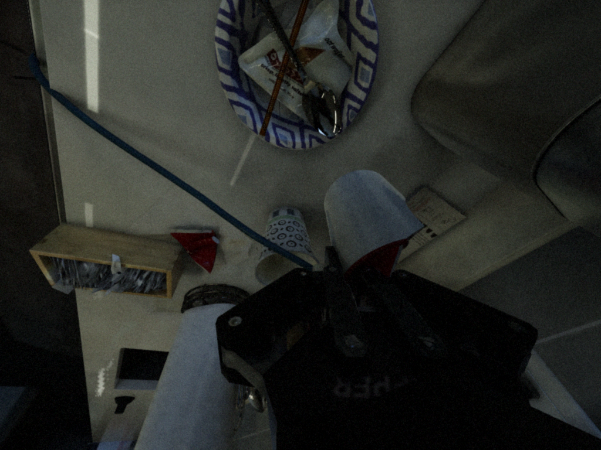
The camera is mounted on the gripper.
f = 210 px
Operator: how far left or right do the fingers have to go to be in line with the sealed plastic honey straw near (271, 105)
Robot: 5.9 cm left
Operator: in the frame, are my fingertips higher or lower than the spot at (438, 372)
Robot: higher
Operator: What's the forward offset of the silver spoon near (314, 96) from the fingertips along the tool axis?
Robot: roughly 8.9 cm
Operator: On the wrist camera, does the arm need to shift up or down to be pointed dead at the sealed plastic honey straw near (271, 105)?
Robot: up
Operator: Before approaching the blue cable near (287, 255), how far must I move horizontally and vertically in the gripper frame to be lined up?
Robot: 4.4 cm left, 2.5 cm down
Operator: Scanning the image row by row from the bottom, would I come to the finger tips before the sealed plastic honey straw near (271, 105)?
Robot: yes
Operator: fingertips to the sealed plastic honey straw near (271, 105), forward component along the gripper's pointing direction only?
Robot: roughly 7.6 cm
